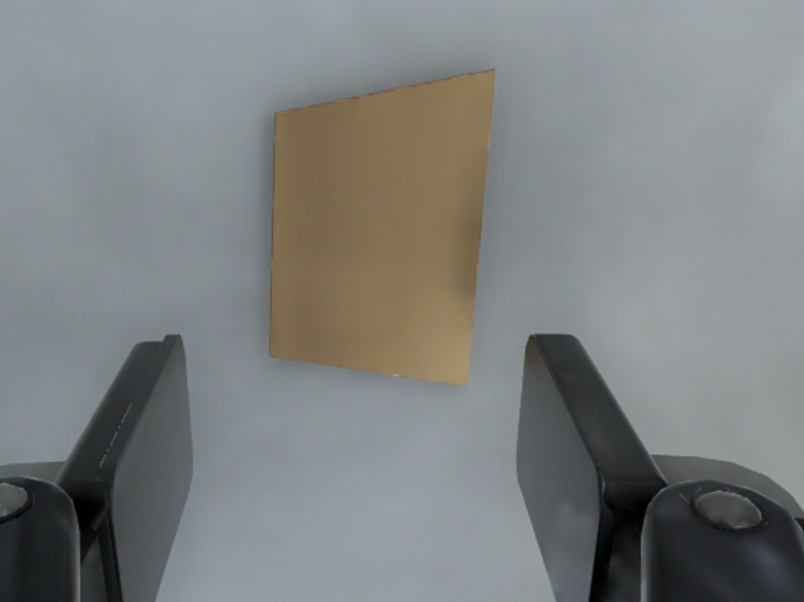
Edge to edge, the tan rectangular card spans 32 millimeters.
